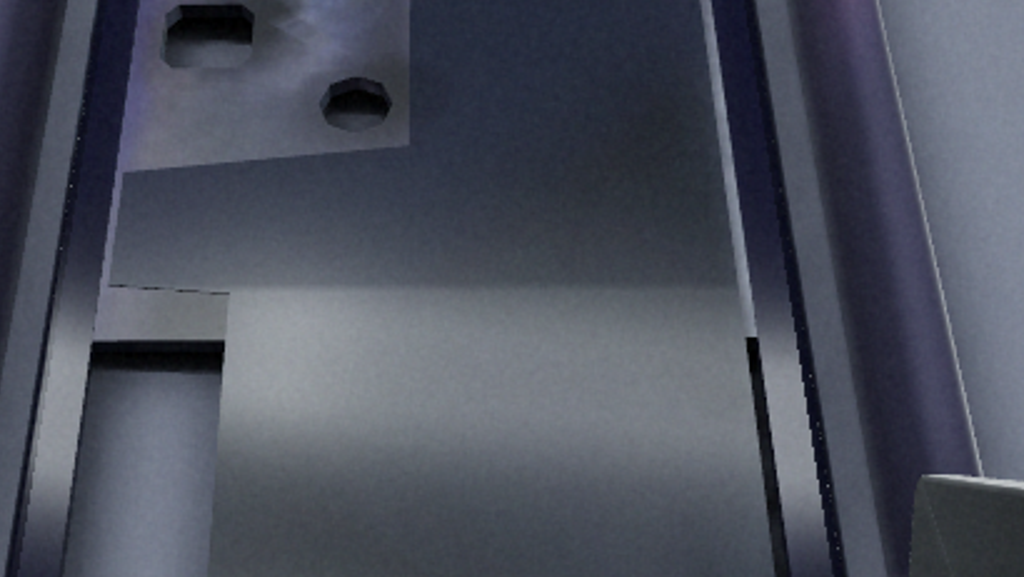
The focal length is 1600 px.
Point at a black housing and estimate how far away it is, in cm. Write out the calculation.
Pixel: (445, 368)
Opposite edges: (50, 293), (818, 390)
Size in the image = √((818 - 50)² + (390 - 293)²) = 774 px
True size ≈ 7.2 cm
Distance = focal length · true size / size in the image = 1600 · 7.2 / 774 = 14.9 cm
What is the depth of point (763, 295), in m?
0.150
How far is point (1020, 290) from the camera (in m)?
0.157
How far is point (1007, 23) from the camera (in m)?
0.177
